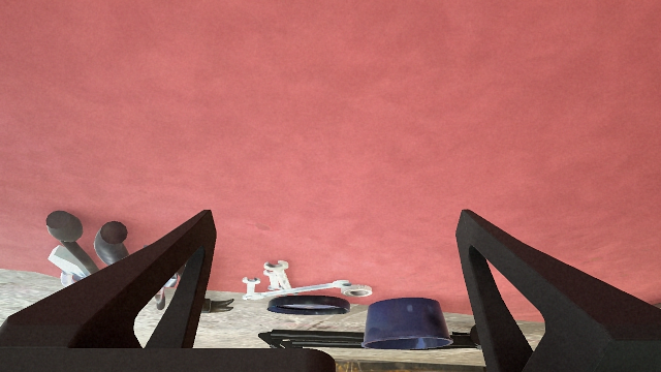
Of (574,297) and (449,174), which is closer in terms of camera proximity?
(574,297)

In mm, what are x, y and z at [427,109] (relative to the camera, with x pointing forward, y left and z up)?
(212, -54, 43)

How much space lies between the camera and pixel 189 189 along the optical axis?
0.957ft

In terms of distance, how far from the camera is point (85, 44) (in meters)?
0.174

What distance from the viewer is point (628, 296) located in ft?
0.287

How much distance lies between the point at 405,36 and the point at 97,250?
329 millimetres

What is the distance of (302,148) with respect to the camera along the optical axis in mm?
244

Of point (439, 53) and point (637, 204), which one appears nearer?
point (439, 53)

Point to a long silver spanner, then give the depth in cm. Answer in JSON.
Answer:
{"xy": [277, 270], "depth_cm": 44.3}

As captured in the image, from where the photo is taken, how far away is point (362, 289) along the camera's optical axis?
51.9cm

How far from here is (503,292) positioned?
558 mm

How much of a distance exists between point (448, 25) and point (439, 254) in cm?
30.0

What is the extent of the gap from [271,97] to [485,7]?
0.365ft

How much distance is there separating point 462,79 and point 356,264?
29.5 centimetres

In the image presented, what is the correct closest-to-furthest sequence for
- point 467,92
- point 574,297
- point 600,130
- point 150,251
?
point 574,297
point 150,251
point 467,92
point 600,130

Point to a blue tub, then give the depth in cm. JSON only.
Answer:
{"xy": [416, 318], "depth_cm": 55.6}

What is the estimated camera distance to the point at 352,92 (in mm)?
201

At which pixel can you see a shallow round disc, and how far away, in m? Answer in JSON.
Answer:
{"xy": [325, 301], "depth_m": 0.539}

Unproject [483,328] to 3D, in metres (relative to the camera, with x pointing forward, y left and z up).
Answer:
(0.131, -0.053, -0.049)

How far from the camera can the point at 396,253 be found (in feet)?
1.359
